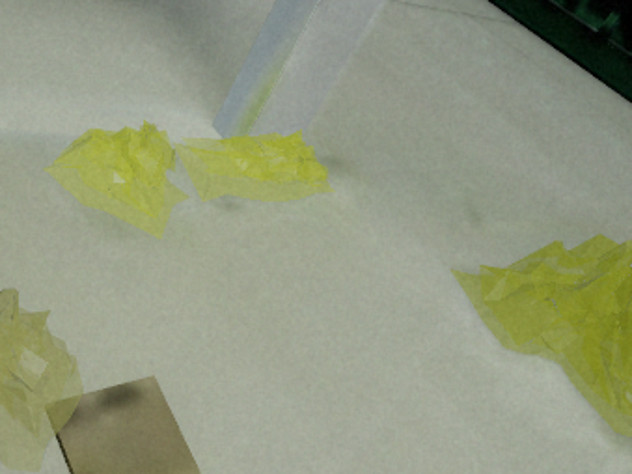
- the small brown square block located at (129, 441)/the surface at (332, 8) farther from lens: the surface at (332, 8)
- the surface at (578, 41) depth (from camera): 43.9 in
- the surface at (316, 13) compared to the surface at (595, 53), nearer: the surface at (316, 13)
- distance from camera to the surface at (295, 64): 18.9 in
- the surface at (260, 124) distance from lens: 19.5 in
